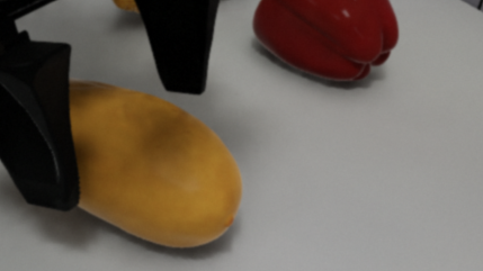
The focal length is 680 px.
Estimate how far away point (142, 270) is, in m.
0.292
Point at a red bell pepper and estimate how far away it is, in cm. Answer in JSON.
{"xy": [324, 5], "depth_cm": 42.2}
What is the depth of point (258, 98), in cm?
42.6
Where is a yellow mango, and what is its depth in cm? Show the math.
Location: (139, 180)
Edges: (131, 233), (164, 100)
Size in pixels = √((164 - 131)² + (233 - 100)²) = 137 px
Actual size ≈ 6.0 cm
Distance from the camera = focal length · actual size / size in pixels = 680 · 6.0 / 137 = 29.8 cm
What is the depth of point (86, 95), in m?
0.292
